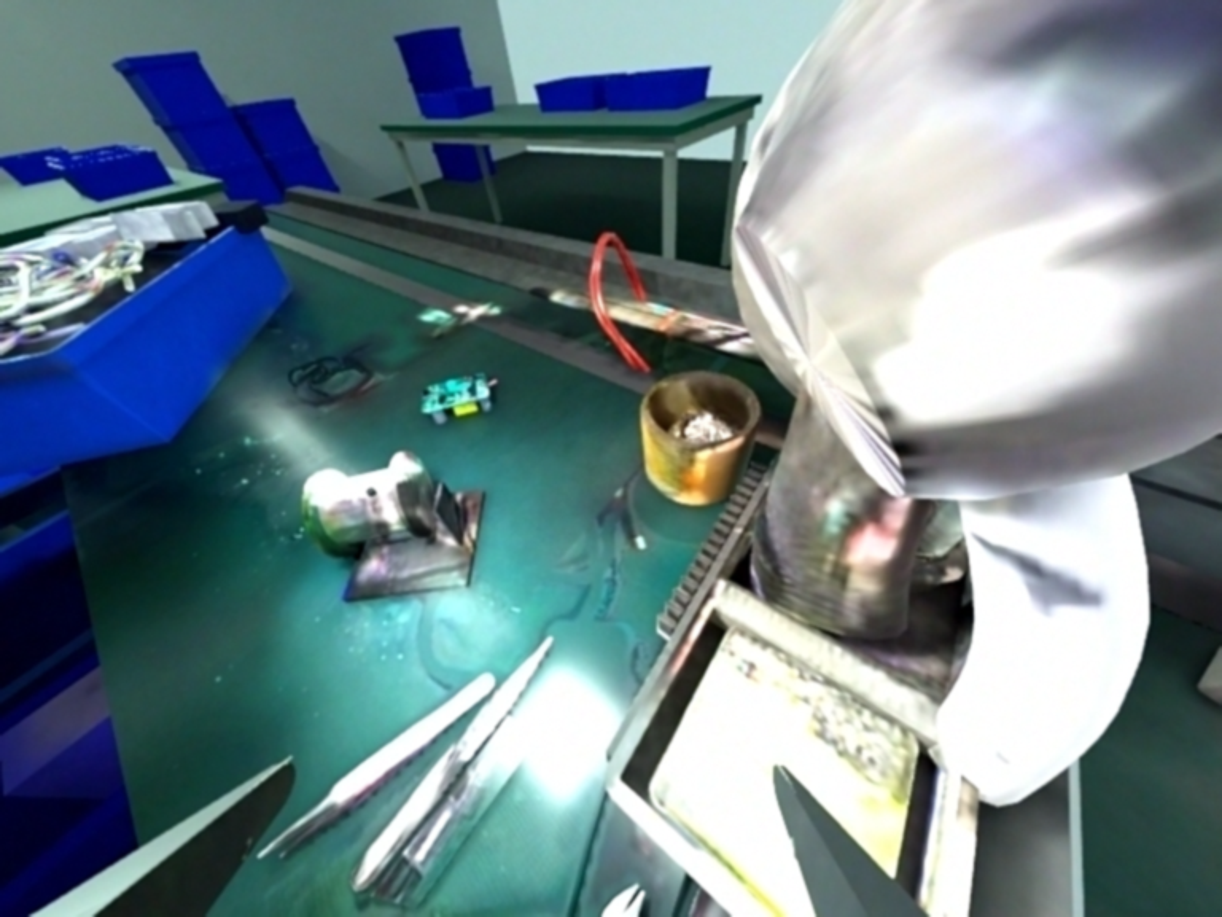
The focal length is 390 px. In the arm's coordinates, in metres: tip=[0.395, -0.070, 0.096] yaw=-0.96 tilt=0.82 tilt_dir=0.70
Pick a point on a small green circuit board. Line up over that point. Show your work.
Small green circuit board: pixel (462, 403)
Where the gripper would land: (604, 781)
Error right in the picture ≈ -0.134 m
Error up in the picture ≈ 0.270 m
Picture right, in the arm's axes = (cos(yaw), sin(yaw)) = (cos(-0.96), sin(-0.96)) = (0.574, -0.819)
Picture up, in the arm's axes = (-sin(yaw), cos(yaw)) = (0.819, 0.574)
Move = error right × picture right + error up × picture up = -0.134 × (0.574, -0.819) + 0.270 × (0.819, 0.574) = (0.144, 0.265) m
Target = tip + move = (0.395, -0.070) + (0.144, 0.265) = (0.539, 0.195) m
Length of the move = √(0.144² + 0.265²) = 0.302 m
Already lined up (within 0.02 m)? 0.302 ≥ 0.02, so no
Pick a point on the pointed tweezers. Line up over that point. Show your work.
Pointed tweezers: pixel (427, 795)
Where the gripper would land: (604, 781)
Error right in the picture ≈ -0.084 m
Error up in the picture ≈ -0.005 m
Picture right, in the arm's axes = (cos(yaw), sin(yaw)) = (cos(-0.96), sin(-0.96)) = (0.574, -0.819)
Picture up, in the arm's axes = (-sin(yaw), cos(yaw)) = (0.819, 0.574)
Move = error right × picture right + error up × picture up = -0.084 × (0.574, -0.819) + (-0.005) × (0.819, 0.574) = (-0.052, 0.066) m
Target = tip + move = (0.395, -0.070) + (-0.052, 0.066) = (0.343, -0.004) m
Length of the move = √((-0.052)² + 0.066²) = 0.084 m
Already lined up (within 0.02 m)? 0.084 ≥ 0.02, so no
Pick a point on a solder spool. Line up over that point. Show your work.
Solder spool: pixel (417, 526)
Where the gripper would land: (604, 781)
Error right in the picture ≈ -0.120 m
Error up in the picture ≈ 0.125 m
Picture right, in the arm's axes = (cos(yaw), sin(yaw)) = (cos(-0.96), sin(-0.96)) = (0.574, -0.819)
Picture up, in the arm's axes = (-sin(yaw), cos(yaw)) = (0.819, 0.574)
Move = error right × picture right + error up × picture up = -0.120 × (0.574, -0.819) + 0.125 × (0.819, 0.574) = (0.033, 0.170) m
Target = tip + move = (0.395, -0.070) + (0.033, 0.170) = (0.428, 0.100) m
Length of the move = √(0.033² + 0.170²) = 0.173 m
Already lined up (within 0.02 m)? 0.173 ≥ 0.02, so no
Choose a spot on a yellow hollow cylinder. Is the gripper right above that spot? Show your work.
Yellow hollow cylinder: pixel (708, 437)
Where the gripper would land: (604, 781)
Error right in the picture ≈ 0.075 m
Error up in the picture ≈ 0.184 m
Picture right, in the arm's axes = (cos(yaw), sin(yaw)) = (cos(-0.96), sin(-0.96)) = (0.574, -0.819)
Picture up, in the arm's axes = (-sin(yaw), cos(yaw)) = (0.819, 0.574)
Move = error right × picture right + error up × picture up = 0.075 × (0.574, -0.819) + 0.184 × (0.819, 0.574) = (0.194, 0.044) m
Target = tip + move = (0.395, -0.070) + (0.194, 0.044) = (0.589, -0.026) m
Length of the move = √(0.194² + 0.044²) = 0.199 m
Lined up (within 0.02 m)? 0.199 ≥ 0.02, so no
